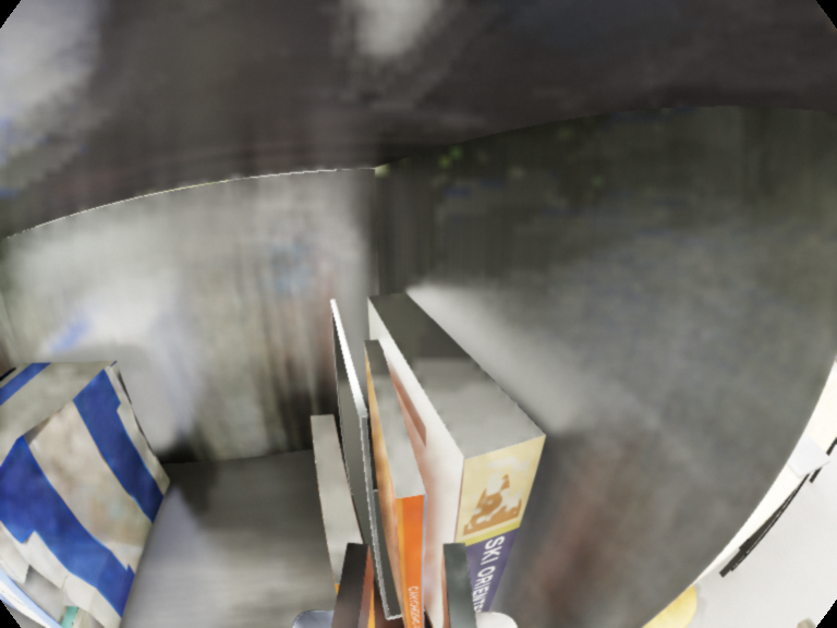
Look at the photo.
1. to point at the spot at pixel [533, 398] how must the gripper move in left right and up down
4.7 centimetres to the right; 4.1 centimetres up
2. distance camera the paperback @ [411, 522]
12.0 centimetres
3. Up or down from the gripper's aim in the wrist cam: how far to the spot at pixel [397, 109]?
13.7 centimetres up
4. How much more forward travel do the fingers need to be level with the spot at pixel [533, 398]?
3.9 centimetres
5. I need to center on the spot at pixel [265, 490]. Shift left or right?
Left
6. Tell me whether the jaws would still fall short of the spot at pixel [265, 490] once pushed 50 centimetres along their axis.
No
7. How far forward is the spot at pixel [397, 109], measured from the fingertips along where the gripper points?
2.8 centimetres
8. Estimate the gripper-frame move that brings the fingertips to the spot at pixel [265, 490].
17.7 centimetres to the left; 19.1 centimetres down; 20.5 centimetres forward
